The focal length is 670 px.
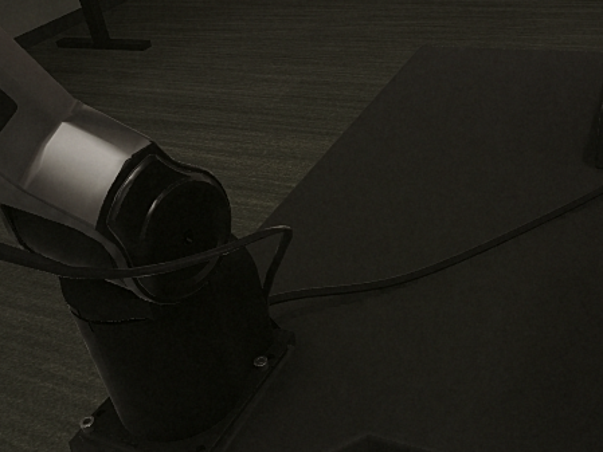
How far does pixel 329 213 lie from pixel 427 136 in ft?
0.503

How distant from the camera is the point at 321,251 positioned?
50.1cm

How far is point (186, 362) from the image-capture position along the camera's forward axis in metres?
0.331

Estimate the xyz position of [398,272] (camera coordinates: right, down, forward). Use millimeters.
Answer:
(68, 33, 466)

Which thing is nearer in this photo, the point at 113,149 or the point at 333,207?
the point at 113,149

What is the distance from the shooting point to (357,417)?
0.365 metres

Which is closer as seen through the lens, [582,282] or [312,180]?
[582,282]

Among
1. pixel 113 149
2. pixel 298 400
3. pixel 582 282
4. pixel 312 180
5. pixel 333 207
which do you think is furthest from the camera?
pixel 312 180

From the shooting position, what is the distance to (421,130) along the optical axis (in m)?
0.645

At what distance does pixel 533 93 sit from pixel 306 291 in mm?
389

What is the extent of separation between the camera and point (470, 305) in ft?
1.399

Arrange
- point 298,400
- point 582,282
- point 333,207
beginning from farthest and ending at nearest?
point 333,207 > point 582,282 > point 298,400

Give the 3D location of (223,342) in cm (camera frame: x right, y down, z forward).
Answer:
(-4.0, 6.1, 35.0)

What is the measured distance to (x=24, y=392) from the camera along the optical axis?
1.546m

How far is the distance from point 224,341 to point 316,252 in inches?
6.37

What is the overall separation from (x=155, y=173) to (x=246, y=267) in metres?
0.111

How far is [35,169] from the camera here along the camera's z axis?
0.257 m

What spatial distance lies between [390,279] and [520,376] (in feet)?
0.364

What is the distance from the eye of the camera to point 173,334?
32.1 cm

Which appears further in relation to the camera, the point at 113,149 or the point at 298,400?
the point at 298,400

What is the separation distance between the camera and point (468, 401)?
0.362 meters

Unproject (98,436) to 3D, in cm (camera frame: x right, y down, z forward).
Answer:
(-11.1, 11.6, 37.4)

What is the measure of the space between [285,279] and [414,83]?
35.8 centimetres
